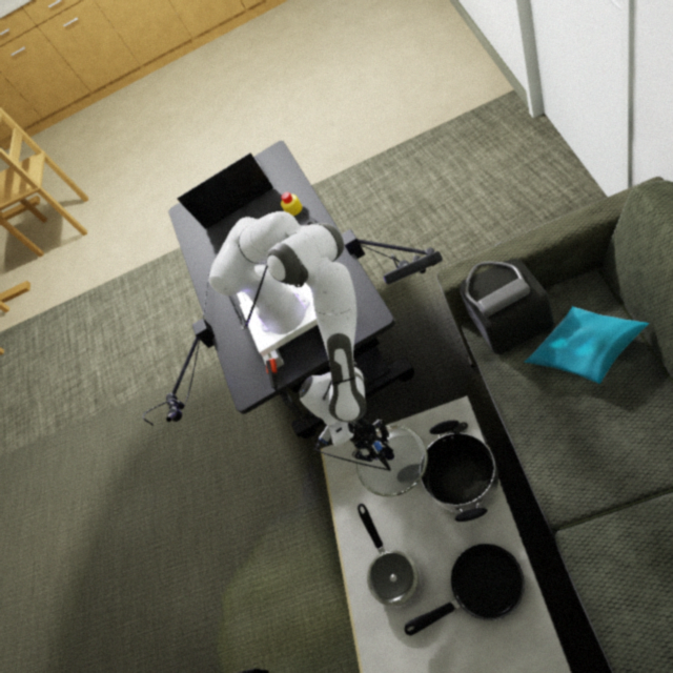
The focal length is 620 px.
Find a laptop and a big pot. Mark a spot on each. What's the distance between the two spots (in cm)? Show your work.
Laptop: pixel (245, 172), depth ≈ 247.6 cm
Big pot: pixel (466, 460), depth ≈ 198.0 cm
Gap across the image ≈ 129.7 cm
Depth gap = 247.6 - 198.0 = 49.6 cm
Straight-line distance = sqrt(gap across the image^2 + depth gap^2) = sqrt(129.7^2 + 49.6^2) = 138.9 cm
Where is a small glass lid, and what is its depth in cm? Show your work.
Pixel: (396, 575)
Edges: (392, 550), (392, 605)
Span in pixels = 605 - 550 = 55 px
True span ≈ 15.0 cm
Distance from the camera = focal length * true span / span in pixels = 620 * 15.0 / 55 = 169.1 cm
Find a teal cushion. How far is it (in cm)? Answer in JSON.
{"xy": [584, 332], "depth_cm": 195.9}
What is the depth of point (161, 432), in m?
3.10
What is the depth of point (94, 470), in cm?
313.2
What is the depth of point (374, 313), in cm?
208.3
